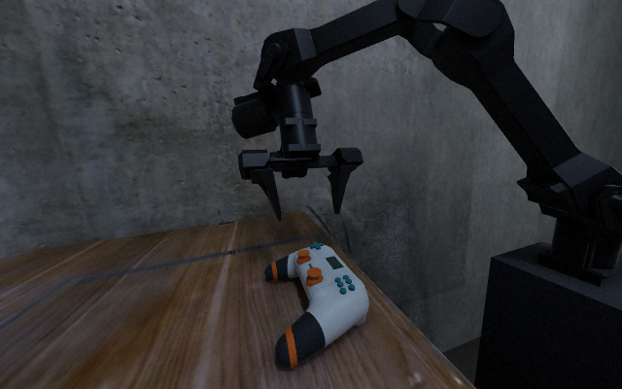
| farther from viewpoint pixel <191, 39> vs pixel <588, 133> | pixel <588, 133> |
| d_depth(pixel <45, 88>, pixel <550, 186>) | 203 mm |
| measured depth of pixel <171, 103> | 533 mm |
| depth reading for pixel <572, 66> | 969 mm |
| sensor-to-pixel <372, 200> distance | 761 mm |
| pixel <191, 39> distance from pixel <588, 133> | 1939 mm |
